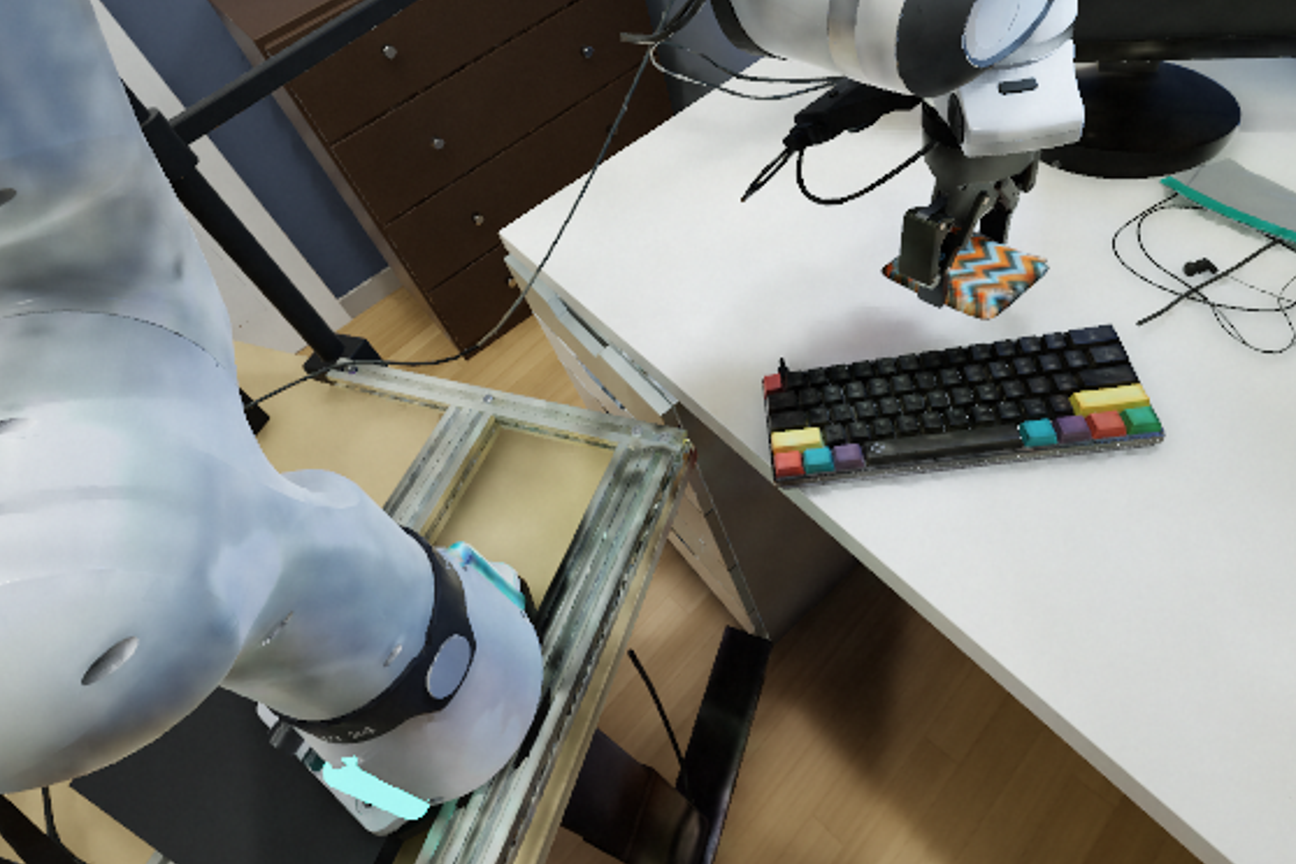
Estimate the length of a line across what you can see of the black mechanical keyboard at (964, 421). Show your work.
Physical span ≈ 10.5 cm
Edge pixels: (956, 346), (970, 468)
Span in pixels = √((970 - 956)² + (468 - 346)²) = 123 px
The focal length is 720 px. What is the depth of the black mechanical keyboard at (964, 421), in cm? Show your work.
Distance = focal length · physical span / span in pixels = 720 · 10.5 / 123 = 61.5 cm
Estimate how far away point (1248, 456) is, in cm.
52.9
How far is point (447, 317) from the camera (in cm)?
178.5
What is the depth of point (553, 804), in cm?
49.4
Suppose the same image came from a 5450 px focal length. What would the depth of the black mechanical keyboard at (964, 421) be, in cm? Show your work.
Distance = focal length · physical span / span in pixels = 5450 · 10.5 / 123 = 465.2 cm
